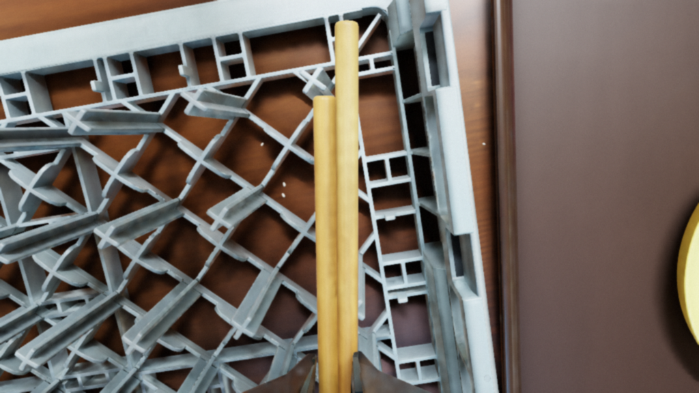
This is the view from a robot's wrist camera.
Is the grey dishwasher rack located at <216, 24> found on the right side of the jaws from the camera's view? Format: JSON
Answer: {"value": false}
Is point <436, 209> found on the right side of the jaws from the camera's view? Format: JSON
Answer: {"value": true}
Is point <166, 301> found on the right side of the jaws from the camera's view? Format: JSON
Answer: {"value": false}
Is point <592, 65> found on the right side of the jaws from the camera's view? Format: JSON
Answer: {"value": true}
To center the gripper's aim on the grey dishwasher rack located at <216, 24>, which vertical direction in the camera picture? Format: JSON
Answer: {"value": "up"}
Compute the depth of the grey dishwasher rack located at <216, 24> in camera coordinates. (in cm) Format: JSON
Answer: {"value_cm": 26}
